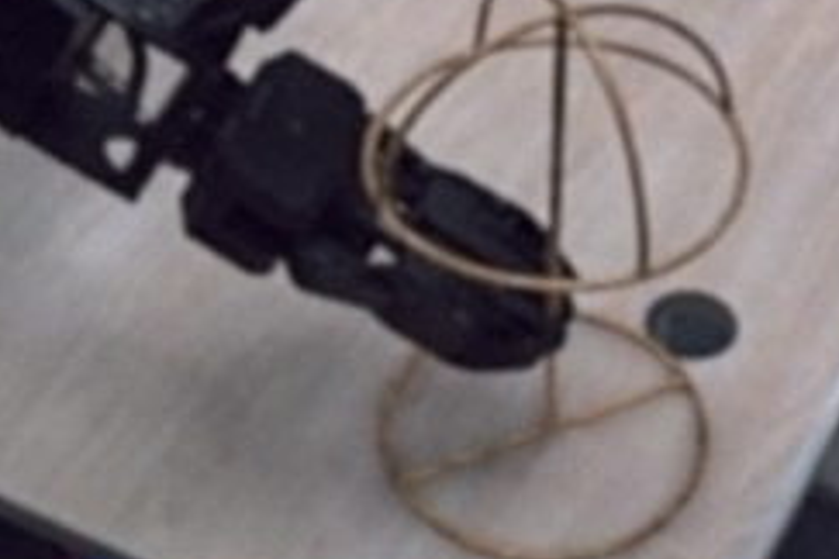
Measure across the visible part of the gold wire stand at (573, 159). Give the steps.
True size ≈ 12.1 cm
Endpoints: (456, 55), (689, 261)
Apparent size = sqrt((689 - 456)^2 + (261 - 55)^2) = 311 px
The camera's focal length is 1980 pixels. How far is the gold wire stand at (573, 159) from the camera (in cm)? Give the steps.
Distance = focal length * true size / apparent size = 1980 * 12.1 / 311 = 77.0 cm
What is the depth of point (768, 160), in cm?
109.4
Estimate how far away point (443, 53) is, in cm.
113.3
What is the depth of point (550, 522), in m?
0.916
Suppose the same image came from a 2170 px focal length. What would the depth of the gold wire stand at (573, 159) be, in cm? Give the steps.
Distance = focal length * true size / apparent size = 2170 * 12.1 / 311 = 84.4 cm
